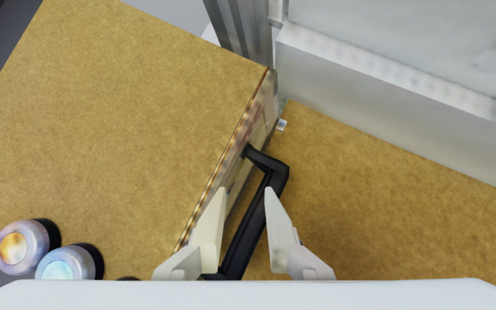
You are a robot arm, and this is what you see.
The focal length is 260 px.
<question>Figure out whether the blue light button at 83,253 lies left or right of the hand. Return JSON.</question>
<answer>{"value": "left"}</answer>
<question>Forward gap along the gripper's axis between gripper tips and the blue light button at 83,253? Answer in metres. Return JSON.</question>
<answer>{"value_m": 0.093}</answer>
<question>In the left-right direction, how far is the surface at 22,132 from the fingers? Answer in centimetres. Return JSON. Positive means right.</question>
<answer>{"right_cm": -35.6}</answer>
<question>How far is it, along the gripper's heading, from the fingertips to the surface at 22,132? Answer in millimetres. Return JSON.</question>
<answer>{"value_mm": 223}</answer>
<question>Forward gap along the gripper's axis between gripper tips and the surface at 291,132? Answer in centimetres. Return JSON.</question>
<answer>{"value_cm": 37.6}</answer>
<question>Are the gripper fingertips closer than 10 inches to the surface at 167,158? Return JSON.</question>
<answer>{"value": true}</answer>
